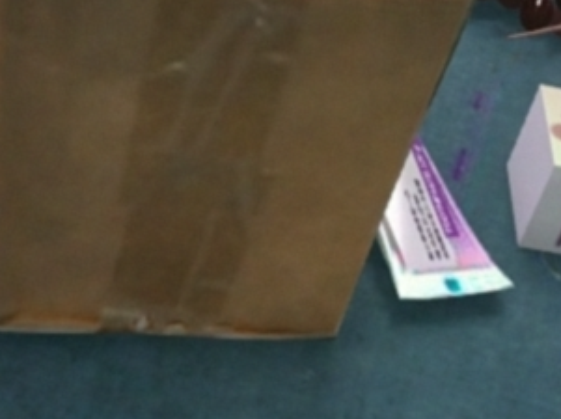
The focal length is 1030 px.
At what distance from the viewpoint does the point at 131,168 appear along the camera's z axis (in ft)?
1.017

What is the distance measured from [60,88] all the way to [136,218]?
5.8 cm

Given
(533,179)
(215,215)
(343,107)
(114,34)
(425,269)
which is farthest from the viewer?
(533,179)

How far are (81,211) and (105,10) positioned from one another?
77mm

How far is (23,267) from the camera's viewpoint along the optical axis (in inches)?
13.21

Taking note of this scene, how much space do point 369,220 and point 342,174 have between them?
0.027 meters

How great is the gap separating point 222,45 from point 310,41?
0.024m

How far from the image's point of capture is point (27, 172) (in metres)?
0.305

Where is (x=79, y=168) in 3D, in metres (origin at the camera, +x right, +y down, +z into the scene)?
(-0.060, -0.012, 0.307)

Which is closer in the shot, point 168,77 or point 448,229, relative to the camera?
point 168,77

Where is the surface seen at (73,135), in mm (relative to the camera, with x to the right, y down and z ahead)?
(-59, -21, 297)

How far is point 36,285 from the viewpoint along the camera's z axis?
34.3cm

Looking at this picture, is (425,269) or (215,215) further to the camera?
(425,269)

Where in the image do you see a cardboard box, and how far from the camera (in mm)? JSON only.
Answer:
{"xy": [155, 181], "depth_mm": 316}

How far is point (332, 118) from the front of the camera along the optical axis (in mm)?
307

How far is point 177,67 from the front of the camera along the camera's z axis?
0.934 ft

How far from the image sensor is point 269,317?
1.225 ft

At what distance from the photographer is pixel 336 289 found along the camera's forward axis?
14.48 inches
